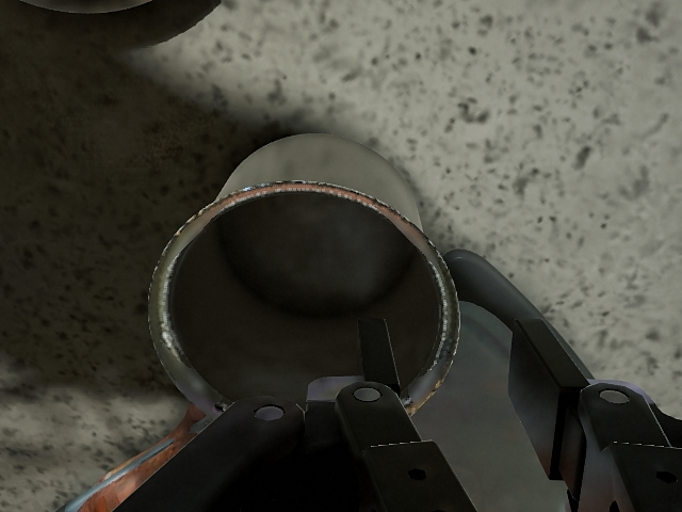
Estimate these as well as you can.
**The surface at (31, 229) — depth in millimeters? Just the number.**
296

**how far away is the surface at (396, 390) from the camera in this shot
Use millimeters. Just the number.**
131

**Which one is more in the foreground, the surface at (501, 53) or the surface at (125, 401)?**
surface at (501, 53)

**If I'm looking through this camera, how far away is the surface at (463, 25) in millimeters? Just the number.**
252

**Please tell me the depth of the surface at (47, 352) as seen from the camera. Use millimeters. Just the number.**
326

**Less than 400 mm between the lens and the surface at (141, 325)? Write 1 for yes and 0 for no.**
1

